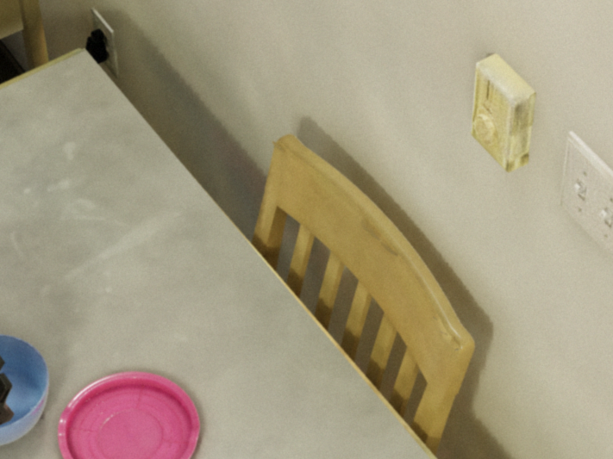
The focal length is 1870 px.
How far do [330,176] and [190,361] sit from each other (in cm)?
30.0

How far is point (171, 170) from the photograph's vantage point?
262.9cm

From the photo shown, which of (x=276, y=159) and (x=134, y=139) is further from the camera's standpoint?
(x=134, y=139)

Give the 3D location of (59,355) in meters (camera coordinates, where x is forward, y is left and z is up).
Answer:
(2.424, 0.320, -0.163)

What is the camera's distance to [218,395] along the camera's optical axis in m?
2.379

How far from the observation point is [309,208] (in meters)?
2.478

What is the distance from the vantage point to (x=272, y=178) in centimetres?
251.5

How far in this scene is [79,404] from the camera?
2362 millimetres

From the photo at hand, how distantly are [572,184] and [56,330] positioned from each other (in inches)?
30.76

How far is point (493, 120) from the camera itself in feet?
6.701

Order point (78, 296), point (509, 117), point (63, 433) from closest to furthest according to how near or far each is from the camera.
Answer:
1. point (509, 117)
2. point (63, 433)
3. point (78, 296)

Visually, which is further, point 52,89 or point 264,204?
point 52,89

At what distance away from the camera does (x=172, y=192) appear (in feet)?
8.539

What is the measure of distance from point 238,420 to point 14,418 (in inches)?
11.09

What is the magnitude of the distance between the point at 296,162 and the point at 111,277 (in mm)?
294

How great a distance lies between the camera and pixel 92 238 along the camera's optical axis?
8.370 feet

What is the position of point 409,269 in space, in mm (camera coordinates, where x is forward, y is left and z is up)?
(2331, -129, -50)
